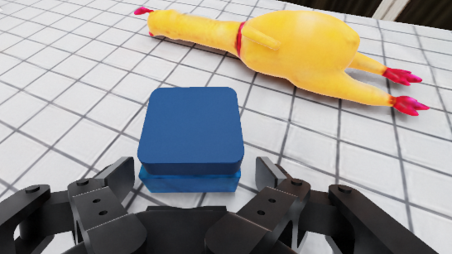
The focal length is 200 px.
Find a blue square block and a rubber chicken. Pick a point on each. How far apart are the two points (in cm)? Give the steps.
Blue square block: at (204, 117), depth ≈ 13.1 cm
Rubber chicken: at (286, 46), depth ≈ 18.3 cm
Difference across the image ≈ 10.1 cm
Depth difference = 18.3 − 13.1 = 5.2 cm
Straight-line distance = √(difference across the image² + depth difference²) = √(10.1² + 5.2²) = 11.4 cm
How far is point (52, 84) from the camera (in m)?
0.23
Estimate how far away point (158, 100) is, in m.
0.14
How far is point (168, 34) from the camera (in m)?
0.26
